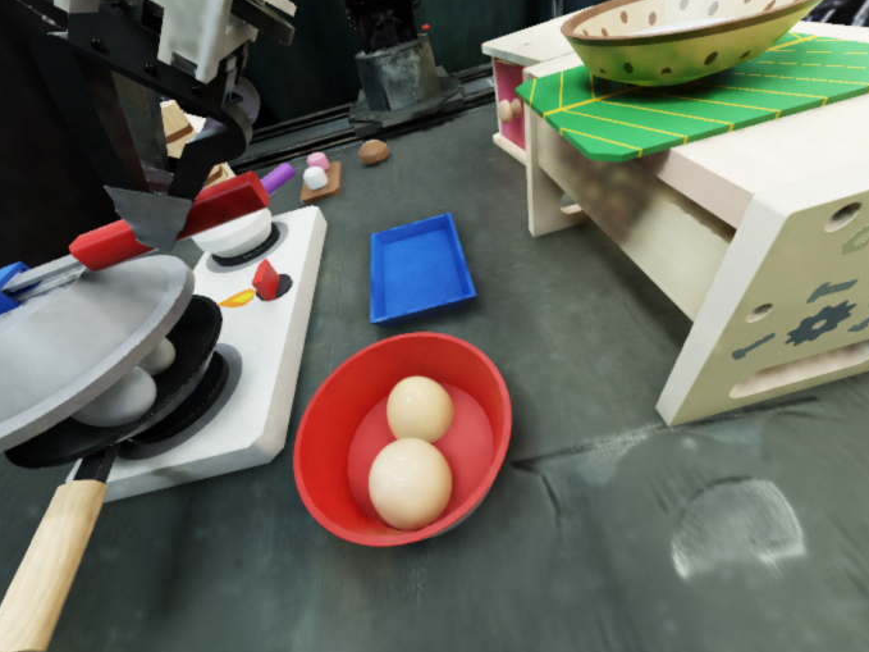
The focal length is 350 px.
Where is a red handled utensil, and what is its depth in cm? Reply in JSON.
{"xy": [97, 251], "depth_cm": 16.1}
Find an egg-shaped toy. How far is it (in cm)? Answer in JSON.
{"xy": [407, 413], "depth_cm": 19.1}
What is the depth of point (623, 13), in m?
0.178
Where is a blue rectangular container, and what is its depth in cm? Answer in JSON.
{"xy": [401, 269], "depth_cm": 32.2}
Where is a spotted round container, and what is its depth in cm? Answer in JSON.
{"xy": [640, 41], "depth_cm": 12.6}
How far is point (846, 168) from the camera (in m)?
0.097
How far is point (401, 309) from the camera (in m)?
0.285
